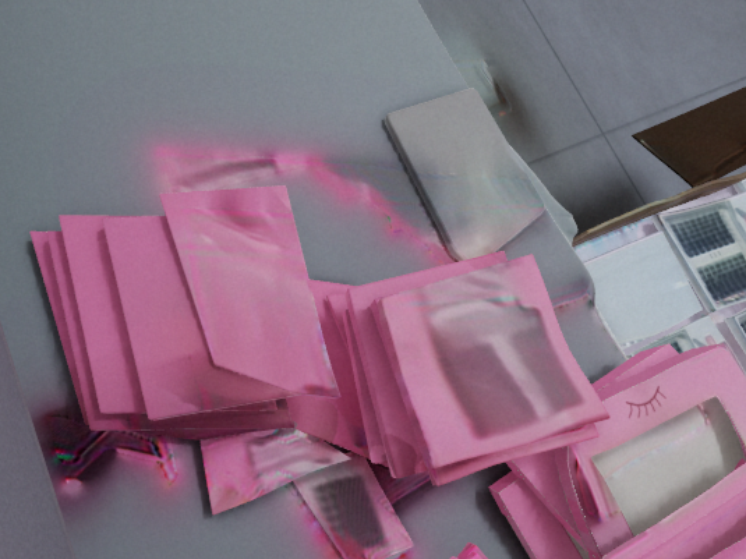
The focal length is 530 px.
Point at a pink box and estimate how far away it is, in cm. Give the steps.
Location: (484, 378)
Opposite edges: (463, 273), (518, 447)
Apparent span = √((518 − 463)² + (447 − 273)²) = 182 px
Physical span ≈ 16.0 cm
Distance = focal length × physical span / apparent span = 530 × 16.0 / 182 = 46.6 cm
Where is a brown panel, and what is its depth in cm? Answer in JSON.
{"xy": [745, 137], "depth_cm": 87.7}
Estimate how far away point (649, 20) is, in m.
1.360
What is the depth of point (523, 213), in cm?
65.0
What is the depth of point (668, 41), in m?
1.347
